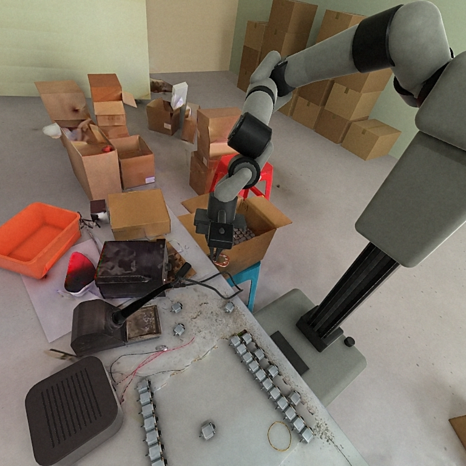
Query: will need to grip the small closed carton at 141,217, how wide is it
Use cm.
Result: I'd put it at 15.6 centimetres.
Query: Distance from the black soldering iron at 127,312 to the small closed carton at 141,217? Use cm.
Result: My estimate is 30.2 centimetres.
